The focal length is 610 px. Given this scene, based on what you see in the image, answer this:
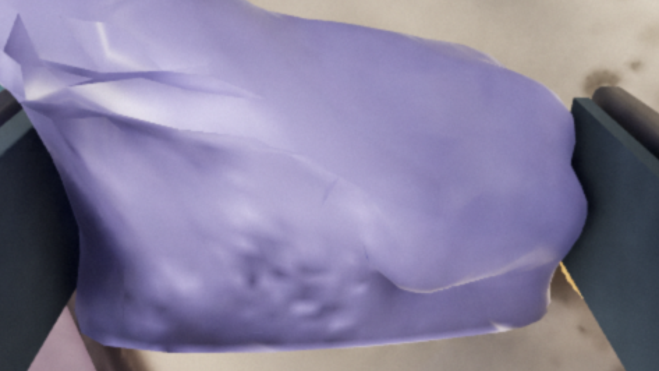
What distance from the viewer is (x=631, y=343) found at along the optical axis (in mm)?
61

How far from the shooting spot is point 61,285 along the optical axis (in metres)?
0.07

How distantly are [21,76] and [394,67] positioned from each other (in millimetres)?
36

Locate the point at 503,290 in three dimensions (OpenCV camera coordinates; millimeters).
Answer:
(20, 12, 72)

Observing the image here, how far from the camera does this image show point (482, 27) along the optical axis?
0.564 feet

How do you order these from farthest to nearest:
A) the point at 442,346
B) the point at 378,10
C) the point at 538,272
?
the point at 378,10 → the point at 442,346 → the point at 538,272

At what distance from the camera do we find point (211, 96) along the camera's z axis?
0.05m

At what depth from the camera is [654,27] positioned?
14.2cm

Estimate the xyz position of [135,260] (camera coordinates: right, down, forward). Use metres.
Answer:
(-0.019, 0.007, 0.061)

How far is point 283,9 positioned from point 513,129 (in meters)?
0.18

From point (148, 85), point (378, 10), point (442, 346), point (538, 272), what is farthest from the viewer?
point (378, 10)

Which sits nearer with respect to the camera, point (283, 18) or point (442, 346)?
point (283, 18)

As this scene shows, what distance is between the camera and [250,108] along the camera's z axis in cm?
5.3

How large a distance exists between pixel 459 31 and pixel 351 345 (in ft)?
0.42

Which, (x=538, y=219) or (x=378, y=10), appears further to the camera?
(x=378, y=10)

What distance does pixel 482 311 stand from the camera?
0.07 meters

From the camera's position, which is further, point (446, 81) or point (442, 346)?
point (442, 346)

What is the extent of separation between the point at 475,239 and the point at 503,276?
12 millimetres

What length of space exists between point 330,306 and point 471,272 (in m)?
0.01

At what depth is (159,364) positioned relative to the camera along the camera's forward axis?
8.67 inches

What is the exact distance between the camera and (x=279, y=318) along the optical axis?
67 millimetres

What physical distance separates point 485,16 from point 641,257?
12.6cm

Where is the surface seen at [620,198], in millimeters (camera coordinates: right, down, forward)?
(31, 1, 64)
